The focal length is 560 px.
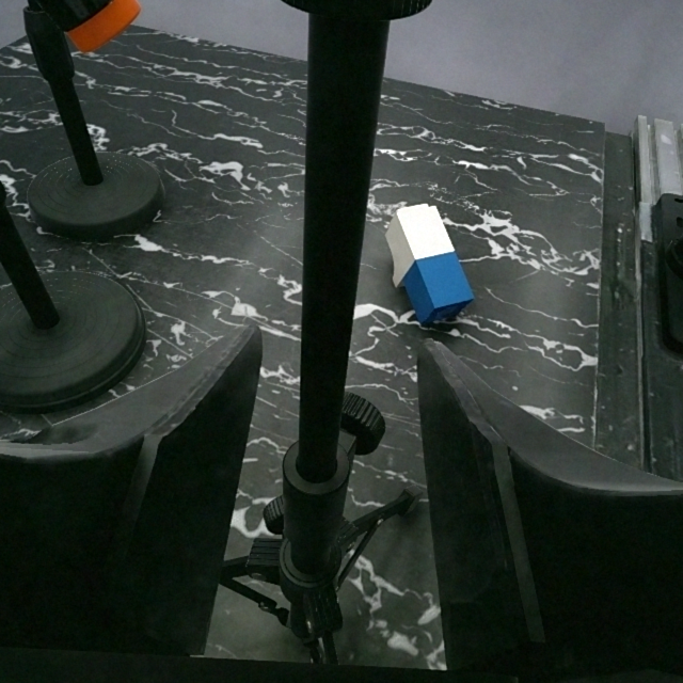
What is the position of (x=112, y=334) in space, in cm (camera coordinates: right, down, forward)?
(-14.9, -0.5, 36.7)

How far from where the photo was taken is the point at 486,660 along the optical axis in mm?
89

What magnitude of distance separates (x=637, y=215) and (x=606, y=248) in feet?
0.192

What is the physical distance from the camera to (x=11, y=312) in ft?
1.222

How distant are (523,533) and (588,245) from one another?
47.3 centimetres

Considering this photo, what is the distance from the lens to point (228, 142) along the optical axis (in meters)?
0.568

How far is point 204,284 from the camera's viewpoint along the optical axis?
1.416 feet

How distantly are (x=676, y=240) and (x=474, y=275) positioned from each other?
0.575ft

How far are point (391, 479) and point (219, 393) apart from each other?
24.3 cm

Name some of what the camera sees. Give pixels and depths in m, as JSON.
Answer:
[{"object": "black tripod stand", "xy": [337, 252], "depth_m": 0.091}, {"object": "black round base stand", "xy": [122, 192], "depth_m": 0.471}]

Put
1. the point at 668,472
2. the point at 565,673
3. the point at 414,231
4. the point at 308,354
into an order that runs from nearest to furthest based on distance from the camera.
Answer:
1. the point at 565,673
2. the point at 308,354
3. the point at 668,472
4. the point at 414,231

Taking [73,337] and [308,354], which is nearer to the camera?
[308,354]

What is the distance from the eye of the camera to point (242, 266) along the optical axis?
44.8 cm

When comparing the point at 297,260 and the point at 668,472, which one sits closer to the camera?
the point at 668,472

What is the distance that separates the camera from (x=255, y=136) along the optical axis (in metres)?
0.579

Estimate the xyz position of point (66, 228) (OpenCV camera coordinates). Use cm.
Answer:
(-21.8, -8.9, 44.8)

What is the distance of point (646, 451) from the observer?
0.371 meters

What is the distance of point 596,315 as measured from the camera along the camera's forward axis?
0.437 m
